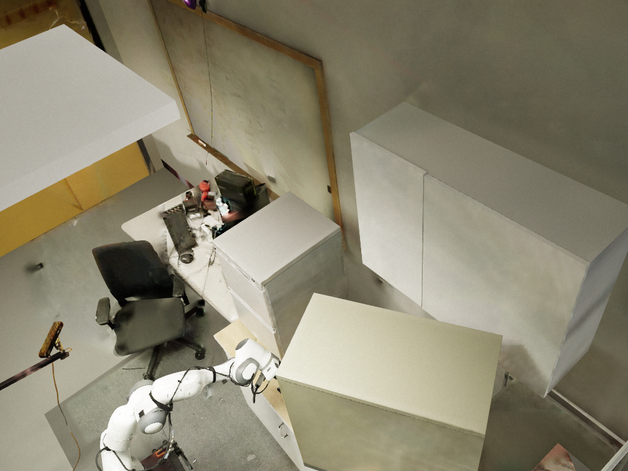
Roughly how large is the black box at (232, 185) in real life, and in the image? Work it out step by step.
Actual size: about 27.7 cm
Edge pixels: (215, 180), (256, 193)
Size in pixels = sqrt((256 - 215)^2 + (193 - 180)^2) = 43 px
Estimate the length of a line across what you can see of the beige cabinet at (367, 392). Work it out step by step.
Actual size: about 71.3 cm
Edge pixels: (276, 372), (488, 419)
Size in pixels = sqrt((488 - 276)^2 + (419 - 372)^2) = 217 px
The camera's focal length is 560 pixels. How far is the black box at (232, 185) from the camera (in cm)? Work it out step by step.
Depth = focal length * actual size / size in pixels = 560 * 27.7 / 43 = 360.7 cm
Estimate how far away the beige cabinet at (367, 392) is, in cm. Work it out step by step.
Depth = focal length * actual size / size in pixels = 560 * 71.3 / 217 = 184.0 cm
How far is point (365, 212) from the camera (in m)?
2.378
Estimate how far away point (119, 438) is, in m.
2.155
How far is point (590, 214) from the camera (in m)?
1.697
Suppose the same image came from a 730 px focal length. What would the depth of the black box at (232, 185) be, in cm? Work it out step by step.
Depth = focal length * actual size / size in pixels = 730 * 27.7 / 43 = 470.3 cm
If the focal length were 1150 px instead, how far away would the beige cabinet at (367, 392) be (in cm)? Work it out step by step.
Depth = focal length * actual size / size in pixels = 1150 * 71.3 / 217 = 377.9 cm
